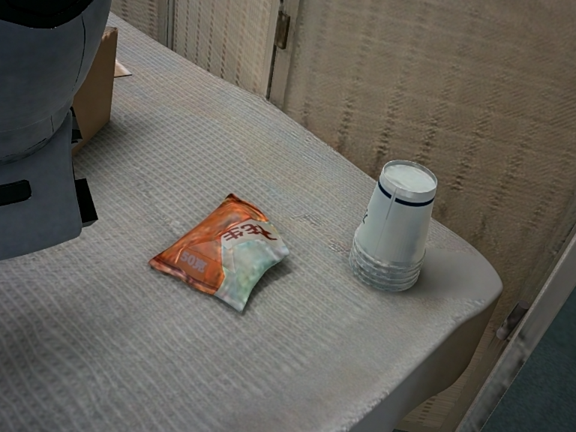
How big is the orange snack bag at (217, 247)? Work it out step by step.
Real size ≈ 8.3 cm
Edges: (193, 228), (257, 281)
Apparent size = √((257 - 193)² + (281 - 228)²) = 83 px
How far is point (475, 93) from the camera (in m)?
0.77
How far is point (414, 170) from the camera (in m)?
0.54
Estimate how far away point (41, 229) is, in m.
0.29
